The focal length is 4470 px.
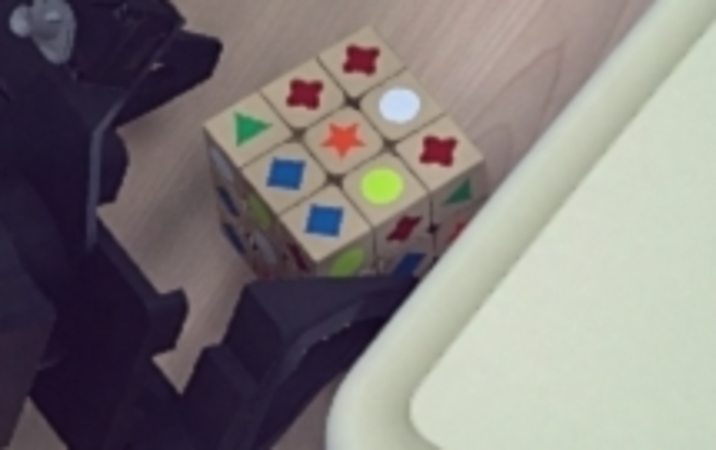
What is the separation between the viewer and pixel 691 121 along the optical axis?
1110 mm

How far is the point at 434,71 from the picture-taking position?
4.284ft

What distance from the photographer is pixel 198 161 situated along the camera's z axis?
1.294 m

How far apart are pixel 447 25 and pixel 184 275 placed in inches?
4.44

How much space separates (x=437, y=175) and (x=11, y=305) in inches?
5.47

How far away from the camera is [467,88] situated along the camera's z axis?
1.302 metres

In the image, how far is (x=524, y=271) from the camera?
3.576 ft

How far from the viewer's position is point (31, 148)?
1.168 m

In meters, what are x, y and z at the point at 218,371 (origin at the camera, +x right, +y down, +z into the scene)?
(-0.037, 0.038, 1.172)

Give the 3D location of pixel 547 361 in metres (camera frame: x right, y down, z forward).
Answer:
(0.046, 0.033, 1.076)

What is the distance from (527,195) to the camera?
110.9 centimetres

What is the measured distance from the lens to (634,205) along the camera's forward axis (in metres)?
1.098

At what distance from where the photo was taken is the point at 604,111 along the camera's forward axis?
112.1cm

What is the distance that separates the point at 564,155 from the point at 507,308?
0.050m

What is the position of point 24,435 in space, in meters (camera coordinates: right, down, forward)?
(-0.093, 0.059, 1.249)

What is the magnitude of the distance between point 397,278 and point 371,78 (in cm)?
5.9
